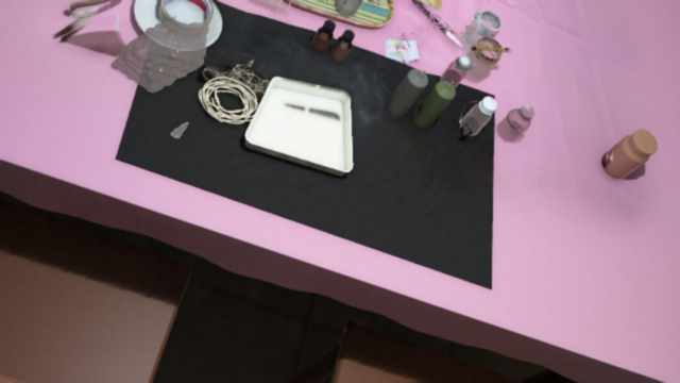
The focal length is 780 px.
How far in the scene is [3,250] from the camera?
132.8cm

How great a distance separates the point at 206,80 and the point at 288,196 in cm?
23.9

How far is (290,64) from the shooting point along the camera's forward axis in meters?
1.358

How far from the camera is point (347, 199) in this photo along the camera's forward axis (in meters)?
1.274

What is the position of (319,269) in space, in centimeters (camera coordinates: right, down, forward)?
(-3.2, 12.2, 122.0)

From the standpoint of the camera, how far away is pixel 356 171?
51.35 inches

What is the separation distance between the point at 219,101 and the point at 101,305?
1.341 feet

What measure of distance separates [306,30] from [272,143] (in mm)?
254

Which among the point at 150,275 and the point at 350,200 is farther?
the point at 150,275

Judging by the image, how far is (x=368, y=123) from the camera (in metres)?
1.357

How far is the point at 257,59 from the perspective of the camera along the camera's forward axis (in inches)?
52.70

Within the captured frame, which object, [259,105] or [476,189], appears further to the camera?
[476,189]

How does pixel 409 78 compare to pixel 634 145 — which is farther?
pixel 634 145

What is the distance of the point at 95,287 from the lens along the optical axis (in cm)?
135.2

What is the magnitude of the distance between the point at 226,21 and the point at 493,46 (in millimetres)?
495

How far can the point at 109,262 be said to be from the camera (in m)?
1.381

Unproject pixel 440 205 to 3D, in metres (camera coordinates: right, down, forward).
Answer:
(0.171, 0.024, 1.332)
